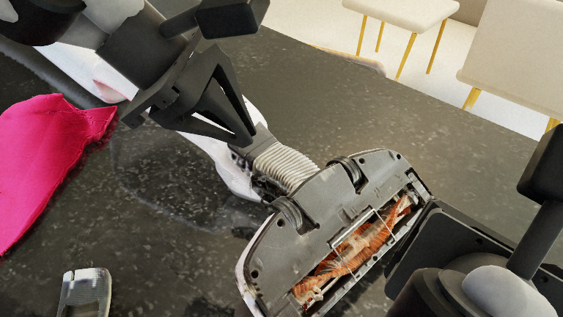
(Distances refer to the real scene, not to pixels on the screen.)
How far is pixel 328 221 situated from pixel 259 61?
0.47 metres

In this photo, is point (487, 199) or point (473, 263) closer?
point (473, 263)

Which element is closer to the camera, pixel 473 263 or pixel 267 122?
pixel 473 263

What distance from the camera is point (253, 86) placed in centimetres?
77.4

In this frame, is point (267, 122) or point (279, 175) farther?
point (267, 122)

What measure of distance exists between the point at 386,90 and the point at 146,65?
1.816ft

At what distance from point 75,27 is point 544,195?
325 millimetres

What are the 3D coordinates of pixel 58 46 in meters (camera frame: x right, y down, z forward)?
(-0.370, -0.185, 0.727)

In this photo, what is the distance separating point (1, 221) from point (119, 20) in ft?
1.05

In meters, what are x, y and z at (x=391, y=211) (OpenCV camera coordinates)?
(0.130, 0.063, 0.519)

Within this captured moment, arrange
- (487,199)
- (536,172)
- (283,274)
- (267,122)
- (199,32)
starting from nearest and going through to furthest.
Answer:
1. (536,172)
2. (199,32)
3. (283,274)
4. (487,199)
5. (267,122)

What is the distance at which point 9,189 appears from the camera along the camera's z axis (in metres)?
0.53

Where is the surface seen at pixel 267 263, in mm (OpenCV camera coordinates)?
(-13, 99, 411)

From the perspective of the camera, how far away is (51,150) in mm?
589

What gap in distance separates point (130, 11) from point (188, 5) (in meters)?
0.77

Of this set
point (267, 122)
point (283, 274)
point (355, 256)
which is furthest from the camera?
point (267, 122)

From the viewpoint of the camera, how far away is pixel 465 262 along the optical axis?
25.2 cm

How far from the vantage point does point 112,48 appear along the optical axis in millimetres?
322

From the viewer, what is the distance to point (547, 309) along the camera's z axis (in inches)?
7.27

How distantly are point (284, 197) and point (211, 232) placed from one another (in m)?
0.11

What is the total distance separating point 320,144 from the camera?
0.66 metres

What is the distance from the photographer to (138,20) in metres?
0.32

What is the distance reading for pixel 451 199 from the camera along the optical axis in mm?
590
